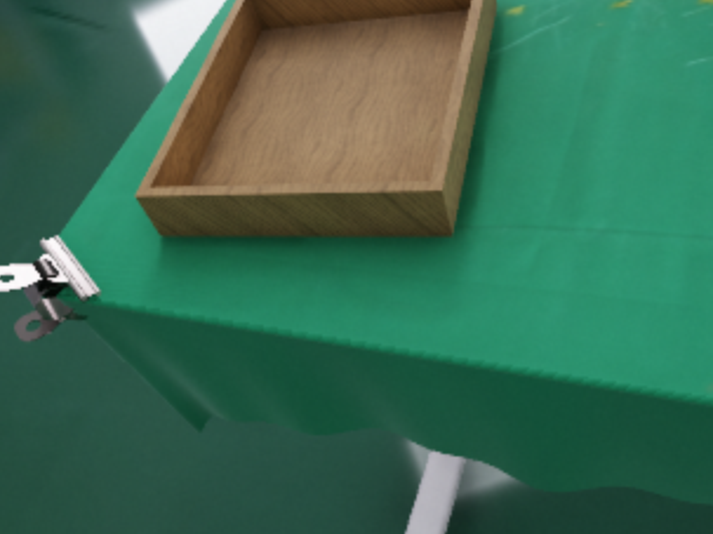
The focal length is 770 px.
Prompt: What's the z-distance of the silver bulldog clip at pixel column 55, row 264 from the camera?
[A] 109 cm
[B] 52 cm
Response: B

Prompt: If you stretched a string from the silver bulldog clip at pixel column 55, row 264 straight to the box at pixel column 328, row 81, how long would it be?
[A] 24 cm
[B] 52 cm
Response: A

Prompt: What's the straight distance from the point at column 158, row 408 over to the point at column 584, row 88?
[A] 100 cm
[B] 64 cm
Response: A

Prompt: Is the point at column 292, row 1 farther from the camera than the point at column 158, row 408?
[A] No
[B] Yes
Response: A

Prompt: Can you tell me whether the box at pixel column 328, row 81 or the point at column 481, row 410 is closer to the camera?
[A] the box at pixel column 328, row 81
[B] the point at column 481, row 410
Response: B

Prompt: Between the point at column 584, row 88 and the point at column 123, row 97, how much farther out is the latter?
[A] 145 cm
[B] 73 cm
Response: A

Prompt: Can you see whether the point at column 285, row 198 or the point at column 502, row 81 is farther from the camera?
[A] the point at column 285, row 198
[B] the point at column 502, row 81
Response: B

